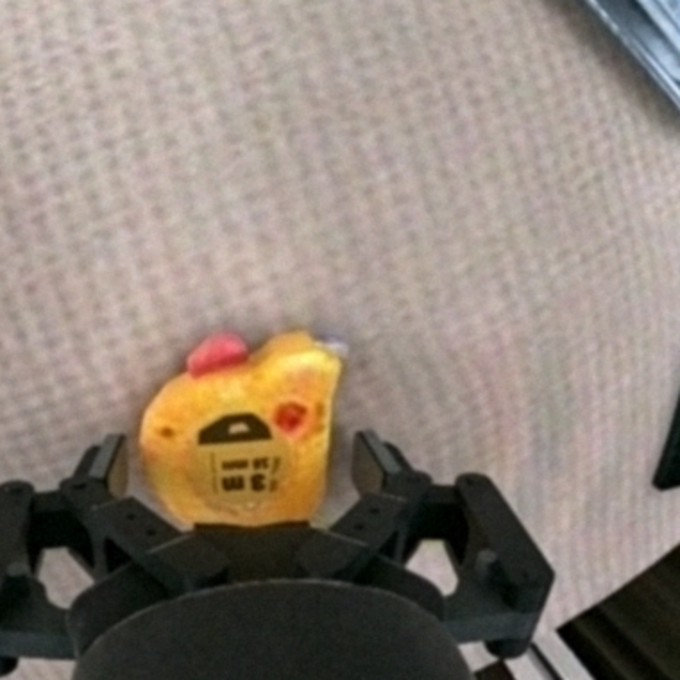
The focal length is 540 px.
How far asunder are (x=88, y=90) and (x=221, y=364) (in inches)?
4.46

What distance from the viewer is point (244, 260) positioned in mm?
197

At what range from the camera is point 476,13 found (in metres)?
0.195

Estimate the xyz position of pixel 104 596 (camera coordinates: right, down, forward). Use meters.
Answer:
(-0.047, 0.059, 0.101)

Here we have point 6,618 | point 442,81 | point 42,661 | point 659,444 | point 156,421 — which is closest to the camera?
point 6,618

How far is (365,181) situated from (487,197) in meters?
0.055

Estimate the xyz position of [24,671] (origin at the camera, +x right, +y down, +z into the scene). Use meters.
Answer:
(-0.159, 0.201, 0.230)

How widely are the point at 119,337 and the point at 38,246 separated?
0.047 metres

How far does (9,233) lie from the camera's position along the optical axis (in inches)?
6.79

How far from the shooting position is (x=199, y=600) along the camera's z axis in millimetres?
75

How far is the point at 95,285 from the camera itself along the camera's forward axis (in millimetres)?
186

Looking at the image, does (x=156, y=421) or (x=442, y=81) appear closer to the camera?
(x=156, y=421)

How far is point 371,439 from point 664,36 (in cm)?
25.1

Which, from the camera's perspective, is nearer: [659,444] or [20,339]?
[20,339]

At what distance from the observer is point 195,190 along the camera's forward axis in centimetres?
18.6

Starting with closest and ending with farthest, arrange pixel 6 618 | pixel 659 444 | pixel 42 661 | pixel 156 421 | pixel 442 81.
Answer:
pixel 6 618 → pixel 156 421 → pixel 442 81 → pixel 42 661 → pixel 659 444

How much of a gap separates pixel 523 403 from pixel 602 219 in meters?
0.093

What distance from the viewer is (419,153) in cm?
20.4

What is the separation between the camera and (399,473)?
16.9 centimetres

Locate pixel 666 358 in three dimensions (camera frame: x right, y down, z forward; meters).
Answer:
(0.185, 0.019, 0.269)

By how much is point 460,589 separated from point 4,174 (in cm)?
20.4

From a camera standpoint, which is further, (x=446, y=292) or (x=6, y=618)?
(x=446, y=292)

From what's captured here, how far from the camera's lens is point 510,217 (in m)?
0.221
